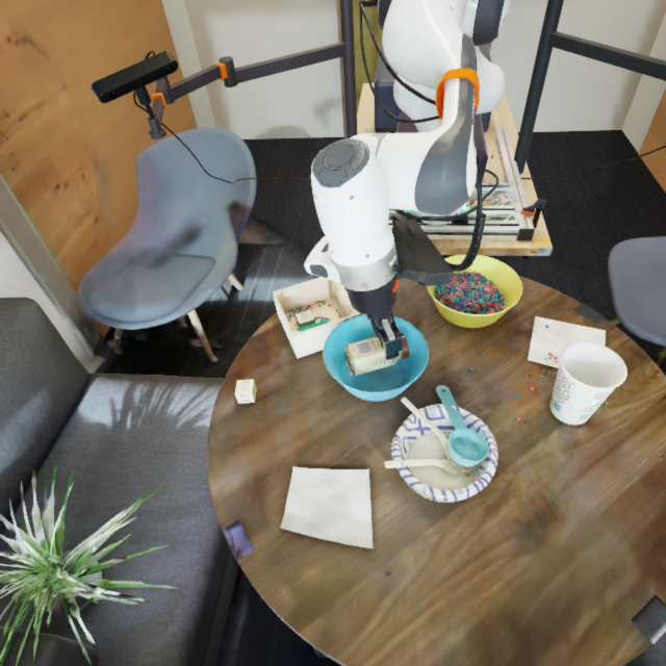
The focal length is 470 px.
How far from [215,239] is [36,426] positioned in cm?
108.2

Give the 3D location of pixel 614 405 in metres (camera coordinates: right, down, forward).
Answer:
(0.457, 0.117, 0.767)

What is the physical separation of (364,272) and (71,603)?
1.02 metres

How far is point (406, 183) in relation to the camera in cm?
57.8

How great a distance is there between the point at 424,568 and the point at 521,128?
1.32 meters

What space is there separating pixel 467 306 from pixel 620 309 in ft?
3.91

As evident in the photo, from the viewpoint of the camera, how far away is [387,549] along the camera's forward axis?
639 millimetres

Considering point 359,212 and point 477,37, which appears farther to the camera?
point 477,37

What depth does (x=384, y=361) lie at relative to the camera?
2.601 feet

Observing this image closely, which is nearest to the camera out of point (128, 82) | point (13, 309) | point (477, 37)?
point (477, 37)

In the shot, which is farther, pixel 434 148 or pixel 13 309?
pixel 13 309

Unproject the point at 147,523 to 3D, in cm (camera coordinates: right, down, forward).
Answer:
(-52.2, 53.7, 132.8)

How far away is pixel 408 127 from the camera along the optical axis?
5.026 ft

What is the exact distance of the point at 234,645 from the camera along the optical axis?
4.841 ft

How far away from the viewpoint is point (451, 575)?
2.004 feet

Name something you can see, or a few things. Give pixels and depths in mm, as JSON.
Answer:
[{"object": "chair", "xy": [195, 220], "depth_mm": 2251}, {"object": "white napkin", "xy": [342, 497], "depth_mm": 689}, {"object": "wooden cube", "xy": [246, 394], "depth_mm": 803}, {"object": "teal measuring scoop", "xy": [461, 452], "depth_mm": 704}, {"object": "container", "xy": [363, 357], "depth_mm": 775}, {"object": "potted plant", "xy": [72, 582], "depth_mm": 1034}]

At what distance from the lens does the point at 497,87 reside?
3.451 feet

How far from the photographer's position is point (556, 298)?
944 mm
